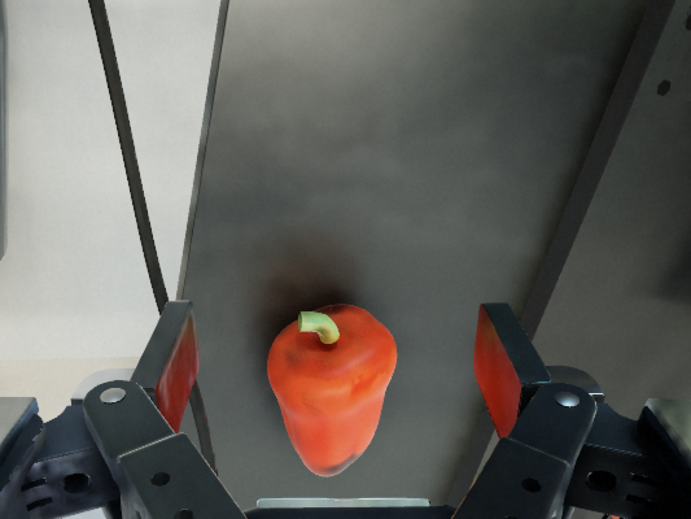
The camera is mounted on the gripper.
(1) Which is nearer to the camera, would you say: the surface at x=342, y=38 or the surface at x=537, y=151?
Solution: The surface at x=342, y=38
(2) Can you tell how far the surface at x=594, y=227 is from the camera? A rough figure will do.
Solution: 11 inches
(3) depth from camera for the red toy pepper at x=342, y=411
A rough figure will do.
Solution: 9 inches
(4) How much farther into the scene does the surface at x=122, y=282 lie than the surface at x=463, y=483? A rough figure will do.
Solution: 26 inches
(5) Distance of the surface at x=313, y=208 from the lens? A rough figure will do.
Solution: 10 inches
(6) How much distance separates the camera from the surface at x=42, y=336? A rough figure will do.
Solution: 39 inches
